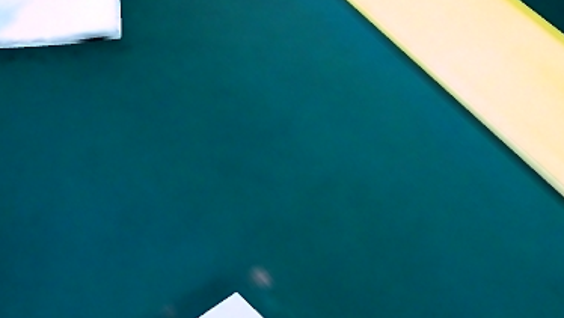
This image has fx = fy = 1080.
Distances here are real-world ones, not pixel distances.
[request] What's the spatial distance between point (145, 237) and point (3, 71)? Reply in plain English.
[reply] The distance is about 6.9 centimeters.
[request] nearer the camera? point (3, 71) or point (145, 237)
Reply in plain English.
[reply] Point (145, 237) is closest.
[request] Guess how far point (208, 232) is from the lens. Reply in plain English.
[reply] Approximately 23.3 centimeters.
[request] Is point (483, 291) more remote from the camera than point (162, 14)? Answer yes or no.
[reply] No
